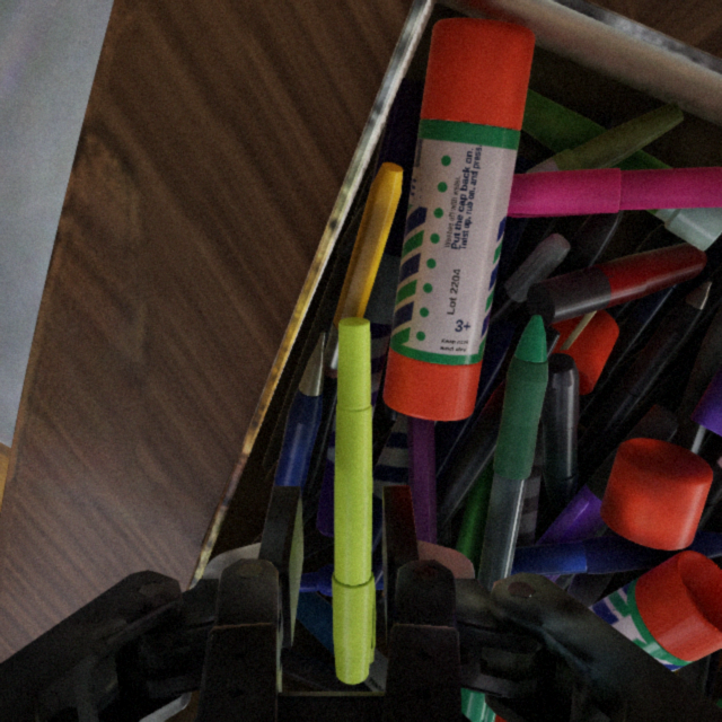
[request] Give the 3D distance separating the dark red marker at [580, 290] and the pink highlighter at [695, 191]. In centimeters, please.
[reply] 3.9cm.
[request] Does the dark red marker at [580, 290] lie beyond 12cm of the camera? (yes/no)
[reply] Yes.
[request] distance from camera to the spot at pixel [424, 547] in centimeters?
[reply] 17.7cm.
[request] Range to the glue stick at [483, 124] in centimeters?
[reply] 19.2cm.
[request] Estimate the camera's range to the spot at pixel [492, 77]. In centimeters, please.
[reply] 18.8cm.
